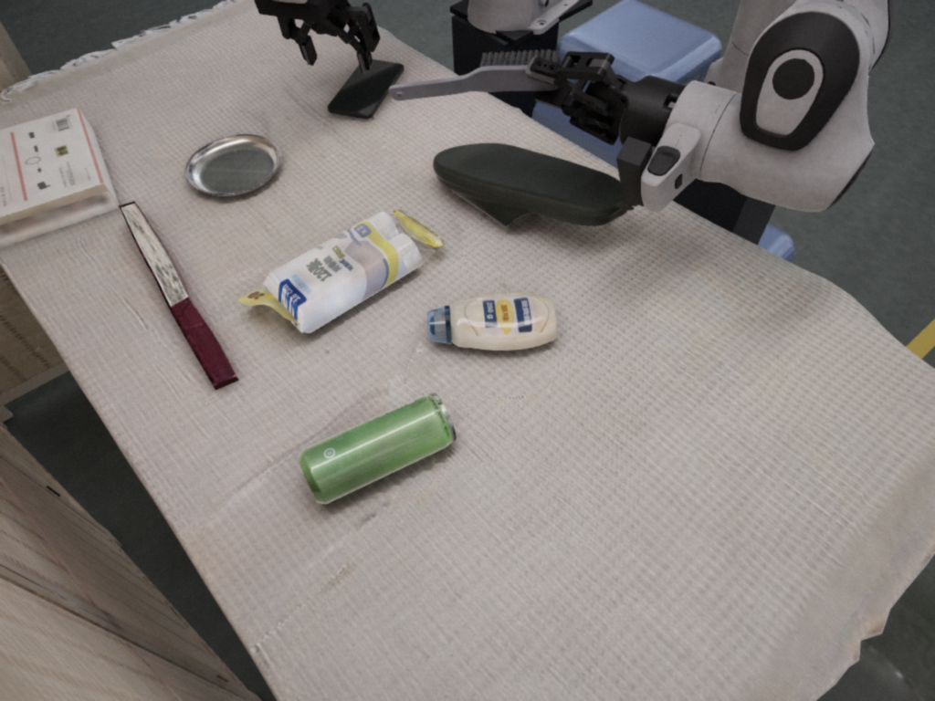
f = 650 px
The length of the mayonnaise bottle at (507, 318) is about 117 mm.
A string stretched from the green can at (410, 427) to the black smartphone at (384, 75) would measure 695 mm.
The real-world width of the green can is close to 57 mm.
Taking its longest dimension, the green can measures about 146 mm.
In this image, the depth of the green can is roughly 621 mm.
